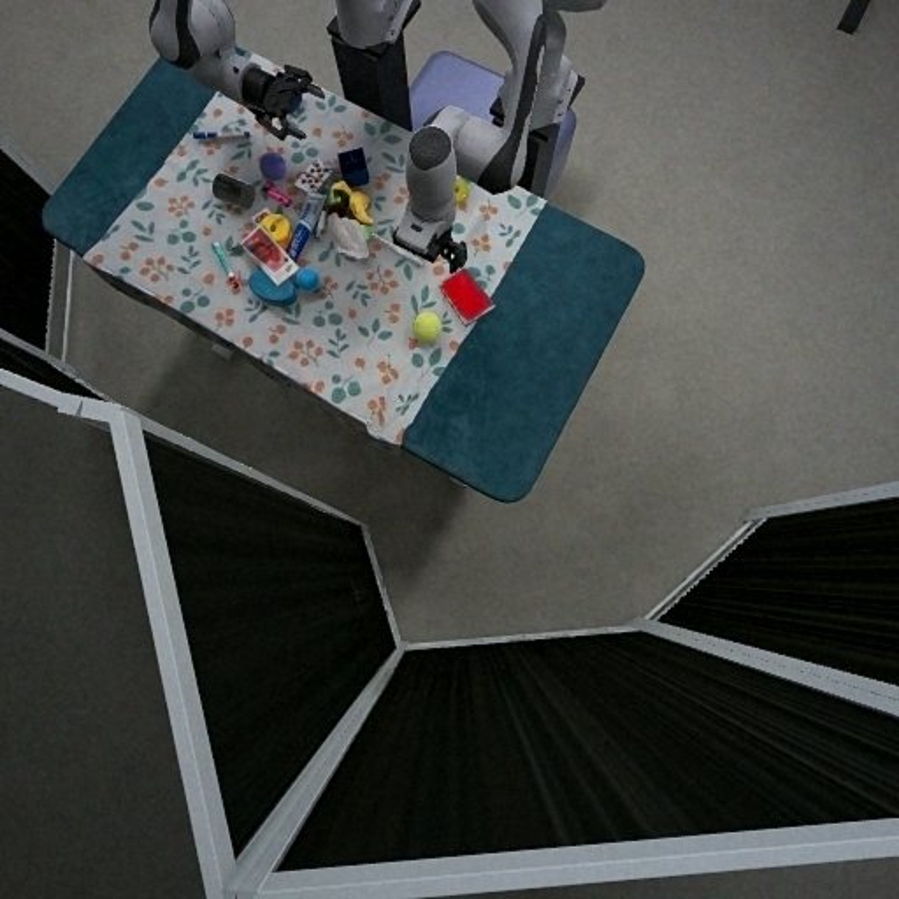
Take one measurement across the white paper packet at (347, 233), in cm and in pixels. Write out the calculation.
Real size ≈ 10.4 cm
Edges: (343, 217), (354, 258)
Apparent size = √((354 − 343)² + (258 − 217)²) = 42 px
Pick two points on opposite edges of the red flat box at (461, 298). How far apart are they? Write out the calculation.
Real size ≈ 8.5 cm
Edges: (451, 306), (480, 286)
Apparent size = √((480 − 451)² + (306 − 286)²) = 35 px
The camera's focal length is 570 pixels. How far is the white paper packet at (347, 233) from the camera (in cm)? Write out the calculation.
Depth = focal length × real size ÷ apparent size = 570 × 10.4 ÷ 42 = 141.1 cm
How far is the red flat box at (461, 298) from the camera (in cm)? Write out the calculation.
Depth = focal length × real size ÷ apparent size = 570 × 8.5 ÷ 35 = 138.4 cm
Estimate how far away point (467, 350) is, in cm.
133.9
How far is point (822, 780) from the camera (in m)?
0.566
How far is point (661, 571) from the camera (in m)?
1.941
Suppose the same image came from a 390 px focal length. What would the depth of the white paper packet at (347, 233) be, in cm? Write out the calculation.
Depth = focal length × real size ÷ apparent size = 390 × 10.4 ÷ 42 = 96.6 cm
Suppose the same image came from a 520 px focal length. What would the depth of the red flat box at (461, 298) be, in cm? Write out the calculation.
Depth = focal length × real size ÷ apparent size = 520 × 8.5 ÷ 35 = 126.3 cm
